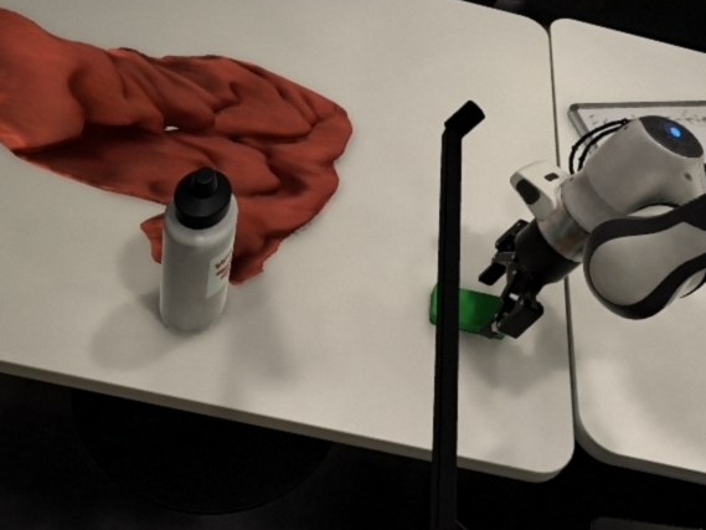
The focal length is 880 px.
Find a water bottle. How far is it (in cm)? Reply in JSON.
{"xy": [207, 262], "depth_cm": 95.8}
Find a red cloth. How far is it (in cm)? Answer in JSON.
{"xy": [36, 102], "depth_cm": 120.5}
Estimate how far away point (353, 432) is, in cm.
102.2
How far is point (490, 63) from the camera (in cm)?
152.4
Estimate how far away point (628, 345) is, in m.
1.183
